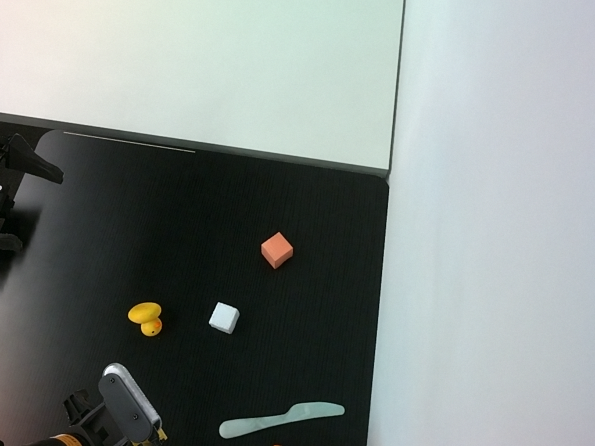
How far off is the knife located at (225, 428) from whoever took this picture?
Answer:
The knife located at (225, 428) sits about 71.7cm away.
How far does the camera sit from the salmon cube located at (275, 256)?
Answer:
About 79.5cm.
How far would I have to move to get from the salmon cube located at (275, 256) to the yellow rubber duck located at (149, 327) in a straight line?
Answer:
Close to 20.7cm.
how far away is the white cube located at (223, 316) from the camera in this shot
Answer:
Depth: 76.2cm.
